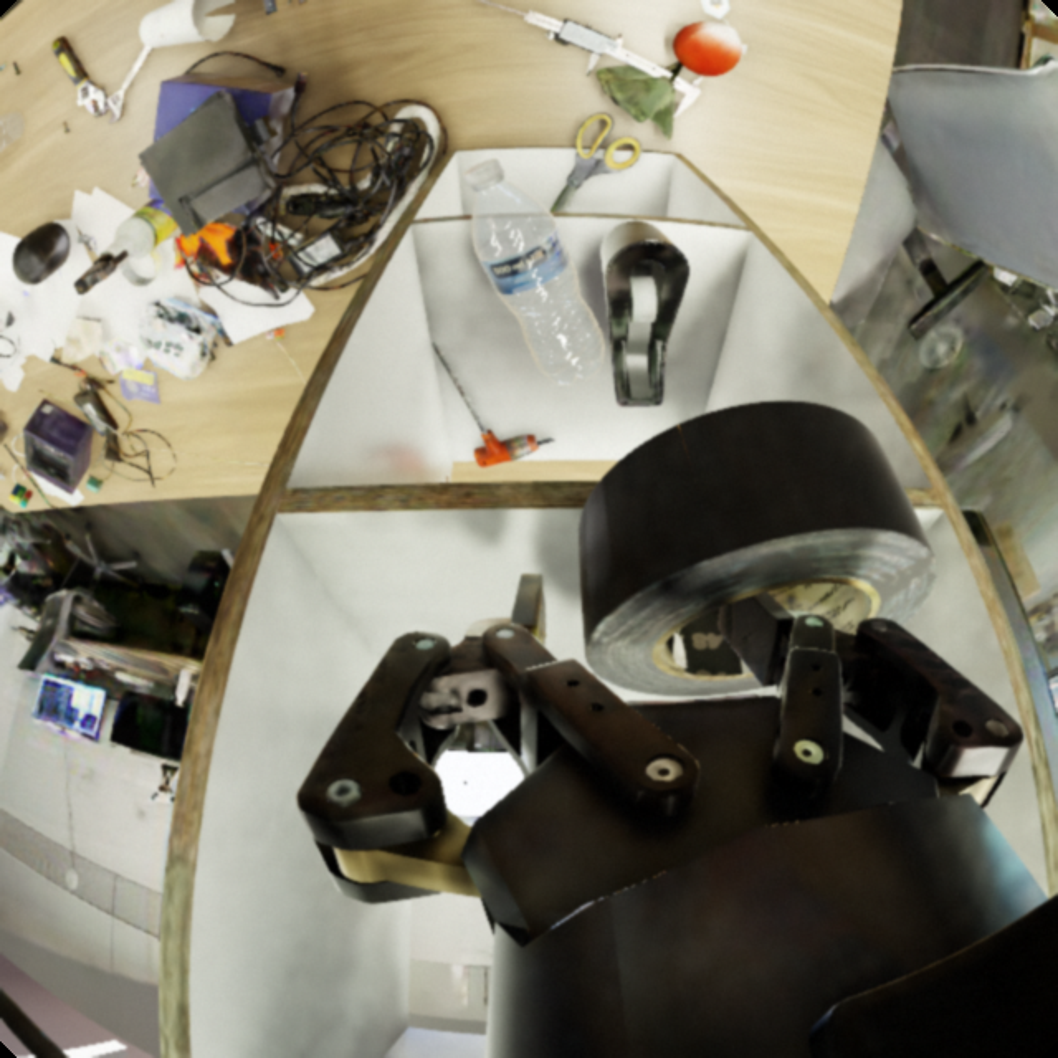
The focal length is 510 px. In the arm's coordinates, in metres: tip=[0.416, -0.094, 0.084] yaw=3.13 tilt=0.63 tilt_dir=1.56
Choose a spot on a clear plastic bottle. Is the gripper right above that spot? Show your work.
Clear plastic bottle: at (536, 286)
Going straight down, the gripper lands at: (624, 523)
Error right in the image ~ -0.033 m
Error up in the image ~ -0.025 m, ignoring height (the point only appears above the landing spot because of the viewpoint)
Image right, in the arm's axes = (cos(yaw), sin(yaw)) = (cos(3.13), sin(3.13)) = (-1.000, 0.012)
Image up, in the arm's axes = (-sin(yaw), cos(yaw)) = (-0.012, -1.000)
Move = error right * image right + error up * image up = -0.033 * (-1.000, 0.012) + (-0.025) * (-0.012, -1.000) = (0.033, 0.025) m
Goal = tip + move = (0.416, -0.094) + (0.033, 0.025) = (0.449, -0.069) m
Distance to move = sqrt(0.033**2 + 0.025**2) = 0.041 m
Lined up (within 0.02 m)? 0.041 >= 0.02, so no
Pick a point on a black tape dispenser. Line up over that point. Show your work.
Black tape dispenser: at (637, 331)
Going straight down, the gripper lands at: (624, 523)
Error right in the image ~ 0.050 m
Error up in the image ~ -0.074 m, ignoring height (the point only appears above the landing spot because of the viewpoint)
Image right, in the arm's axes = (cos(yaw), sin(yaw)) = (cos(3.13), sin(3.13)) = (-1.000, 0.012)
Image up, in the arm's axes = (-sin(yaw), cos(yaw)) = (-0.012, -1.000)
Move = error right * image right + error up * image up = 0.050 * (-1.000, 0.012) + (-0.074) * (-0.012, -1.000) = (-0.049, 0.075) m
Goal = tip + move = (0.416, -0.094) + (-0.049, 0.075) = (0.367, -0.019) m
Distance to move = sqrt((-0.049)**2 + 0.075**2) = 0.090 m
Lined up before the move (within 0.02 m)? 0.090 >= 0.02, so no
